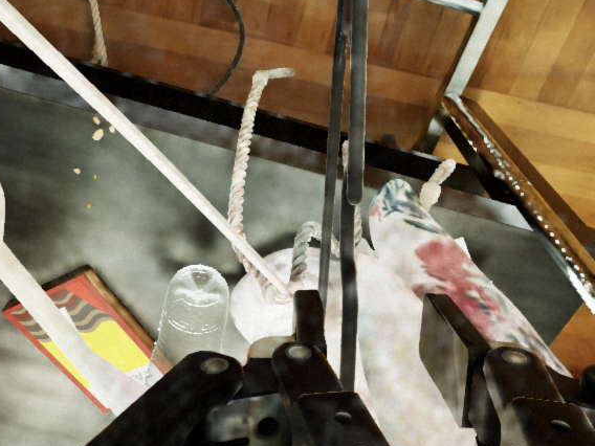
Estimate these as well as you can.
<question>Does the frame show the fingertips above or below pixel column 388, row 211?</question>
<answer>Below</answer>
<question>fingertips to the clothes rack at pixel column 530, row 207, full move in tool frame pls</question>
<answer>Right: 218 millimeters, down: 48 millimeters and forward: 350 millimeters</answer>
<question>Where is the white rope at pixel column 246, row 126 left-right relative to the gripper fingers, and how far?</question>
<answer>Left: 53 millimeters</answer>
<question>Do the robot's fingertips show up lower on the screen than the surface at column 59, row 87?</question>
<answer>Yes</answer>
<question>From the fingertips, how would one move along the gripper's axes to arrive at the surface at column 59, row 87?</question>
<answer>Left: 224 millimeters, up: 65 millimeters and forward: 344 millimeters</answer>
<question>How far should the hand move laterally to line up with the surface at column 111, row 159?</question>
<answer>Left: 176 millimeters</answer>
